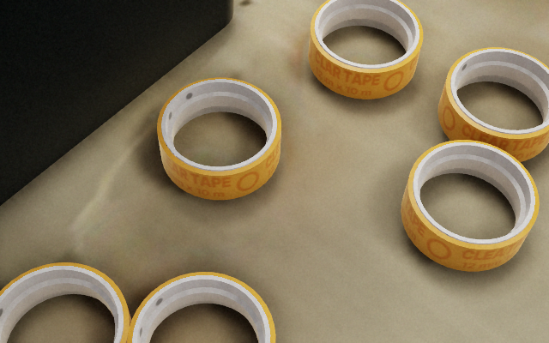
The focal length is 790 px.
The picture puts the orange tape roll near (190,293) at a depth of 0.19 metres.
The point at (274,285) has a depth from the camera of 0.21 metres.
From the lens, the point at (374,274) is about 0.21 metres away.
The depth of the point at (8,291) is 0.19 metres.
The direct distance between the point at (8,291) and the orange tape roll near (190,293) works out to 0.04 metres.
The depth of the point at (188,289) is 0.19 metres.
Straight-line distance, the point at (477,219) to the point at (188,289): 0.08 metres.
